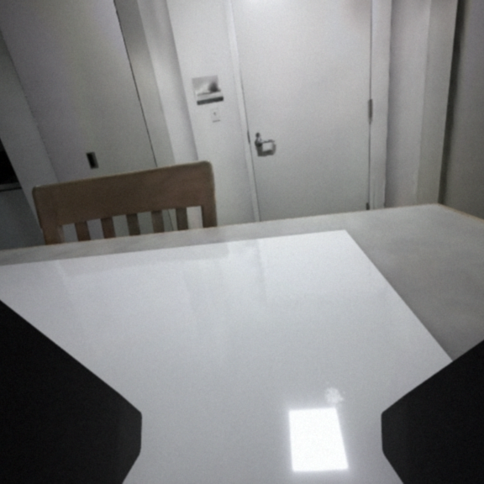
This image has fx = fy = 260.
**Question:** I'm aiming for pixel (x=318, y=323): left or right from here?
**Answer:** right

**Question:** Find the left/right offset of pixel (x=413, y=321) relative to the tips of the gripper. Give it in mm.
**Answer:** 111mm to the right

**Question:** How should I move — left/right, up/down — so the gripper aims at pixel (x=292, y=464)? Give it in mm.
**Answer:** 14mm to the right, then 35mm down

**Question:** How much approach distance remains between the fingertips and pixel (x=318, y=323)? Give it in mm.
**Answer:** around 114mm

